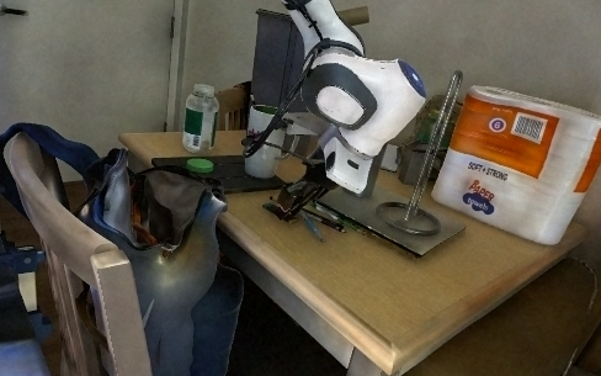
Of the two, the point at (72,128) and the jar at (206,114), the farther is the point at (72,128).
The point at (512,158) sits 95 cm from the camera.
From where the picture was taken, the orange white paper towel pack at (505,181) is about 97 cm away.
Depth comparison of the wooden chair at (105,265) and the metal loop stand at (439,228): the farther is the metal loop stand.
Measured from the camera, the point at (597,53) is 107 cm away.
Comparing how far the point at (568,239) and the point at (245,40) are from the camera, the farther is the point at (245,40).
The camera sees the point at (78,154) at a depth of 69 cm.
The point at (360,239) is at a depth of 80 cm.
